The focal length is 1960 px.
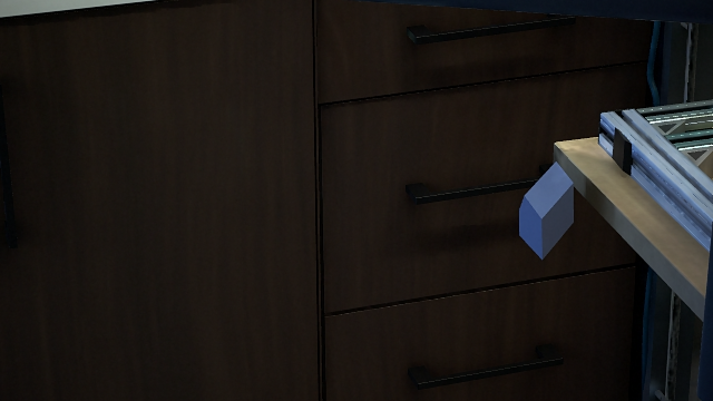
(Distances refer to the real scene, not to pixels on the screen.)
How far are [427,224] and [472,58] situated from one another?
236mm

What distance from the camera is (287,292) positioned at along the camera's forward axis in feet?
8.38

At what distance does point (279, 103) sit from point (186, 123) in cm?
11.8

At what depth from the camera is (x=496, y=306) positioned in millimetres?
2674

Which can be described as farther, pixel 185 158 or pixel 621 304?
pixel 621 304

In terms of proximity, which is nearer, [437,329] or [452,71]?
[452,71]

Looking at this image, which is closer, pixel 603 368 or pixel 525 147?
pixel 525 147

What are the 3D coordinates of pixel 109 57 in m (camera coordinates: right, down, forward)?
(-0.294, -0.171, 2.342)

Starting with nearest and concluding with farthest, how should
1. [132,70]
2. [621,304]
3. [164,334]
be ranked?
[132,70] → [164,334] → [621,304]

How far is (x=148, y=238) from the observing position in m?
2.46

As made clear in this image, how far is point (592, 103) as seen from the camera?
2.59 meters

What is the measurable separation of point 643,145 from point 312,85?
0.54 m

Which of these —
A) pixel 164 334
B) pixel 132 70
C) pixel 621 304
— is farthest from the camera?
pixel 621 304

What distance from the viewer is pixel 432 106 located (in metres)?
2.52

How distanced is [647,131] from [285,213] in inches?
23.47

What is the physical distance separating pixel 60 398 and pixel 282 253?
1.112 ft

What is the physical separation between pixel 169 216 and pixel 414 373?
429 millimetres

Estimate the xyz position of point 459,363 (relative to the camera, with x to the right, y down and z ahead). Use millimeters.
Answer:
(141, 224, 2694)

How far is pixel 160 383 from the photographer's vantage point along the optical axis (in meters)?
2.55

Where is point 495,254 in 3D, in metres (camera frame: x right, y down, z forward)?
(0.186, 0.073, 2.638)

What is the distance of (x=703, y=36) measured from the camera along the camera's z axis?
8.266 feet

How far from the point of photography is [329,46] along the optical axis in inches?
95.63

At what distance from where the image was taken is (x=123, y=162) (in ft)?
7.89
